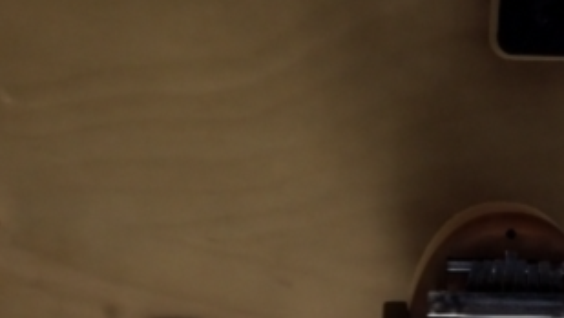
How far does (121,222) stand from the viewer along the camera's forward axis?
0.194 m

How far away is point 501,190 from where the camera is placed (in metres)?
0.170

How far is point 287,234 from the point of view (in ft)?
0.607

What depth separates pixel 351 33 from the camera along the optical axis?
17.1 centimetres

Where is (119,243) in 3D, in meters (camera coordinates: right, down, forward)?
(-0.049, 0.027, 0.195)

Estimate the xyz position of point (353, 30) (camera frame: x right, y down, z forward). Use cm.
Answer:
(2.2, -3.6, 17.1)

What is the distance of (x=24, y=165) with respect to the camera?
7.72 inches

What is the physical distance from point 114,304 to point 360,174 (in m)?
0.091

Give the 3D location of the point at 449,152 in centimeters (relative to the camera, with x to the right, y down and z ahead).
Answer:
(5.1, -0.2, 17.1)

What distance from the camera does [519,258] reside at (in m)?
0.137

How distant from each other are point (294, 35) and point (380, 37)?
0.97 inches

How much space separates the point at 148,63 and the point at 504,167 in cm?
10.9

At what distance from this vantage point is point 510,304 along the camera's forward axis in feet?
0.430

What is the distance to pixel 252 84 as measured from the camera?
17.9 cm

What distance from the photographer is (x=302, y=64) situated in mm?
175
